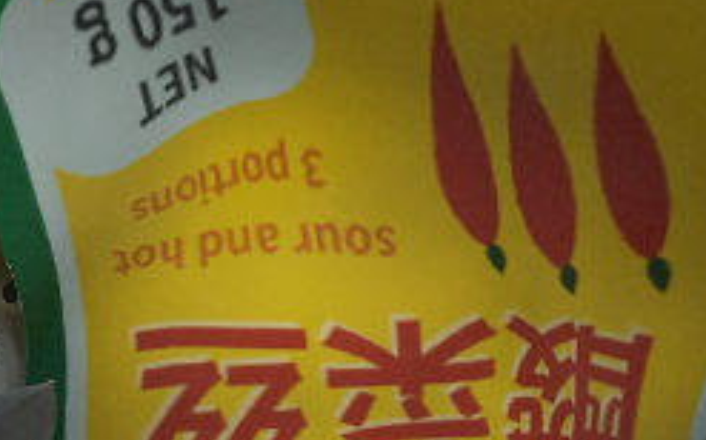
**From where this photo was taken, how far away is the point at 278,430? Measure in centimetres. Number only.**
25.1

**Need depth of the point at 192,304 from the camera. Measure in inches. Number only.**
9.7

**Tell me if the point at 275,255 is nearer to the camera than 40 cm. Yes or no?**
Yes.

